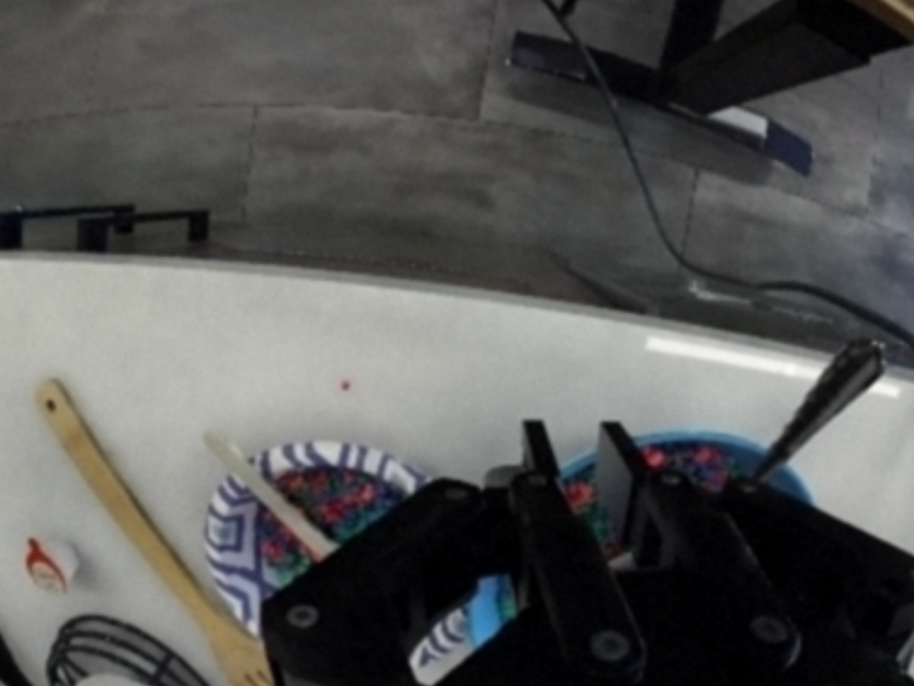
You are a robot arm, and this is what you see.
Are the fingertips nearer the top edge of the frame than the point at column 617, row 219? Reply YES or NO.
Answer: NO
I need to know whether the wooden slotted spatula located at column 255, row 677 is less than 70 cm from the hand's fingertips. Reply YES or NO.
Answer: YES
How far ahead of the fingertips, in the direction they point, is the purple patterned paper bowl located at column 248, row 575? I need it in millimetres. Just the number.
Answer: 82
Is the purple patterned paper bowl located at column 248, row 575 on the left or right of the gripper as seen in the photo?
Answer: left
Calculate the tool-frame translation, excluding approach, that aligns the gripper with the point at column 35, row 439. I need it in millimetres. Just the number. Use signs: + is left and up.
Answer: 315, -49
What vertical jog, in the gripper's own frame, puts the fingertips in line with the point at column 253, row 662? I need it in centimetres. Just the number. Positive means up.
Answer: -20.8
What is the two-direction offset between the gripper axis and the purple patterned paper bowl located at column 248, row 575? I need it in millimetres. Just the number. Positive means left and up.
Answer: 154, -117
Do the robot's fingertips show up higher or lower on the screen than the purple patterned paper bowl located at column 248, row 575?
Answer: higher
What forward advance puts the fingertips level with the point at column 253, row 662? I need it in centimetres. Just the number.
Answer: 9.8
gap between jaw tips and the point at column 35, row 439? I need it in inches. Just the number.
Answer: 13.3
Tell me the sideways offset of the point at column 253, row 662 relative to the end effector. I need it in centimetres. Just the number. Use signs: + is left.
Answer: 17.8
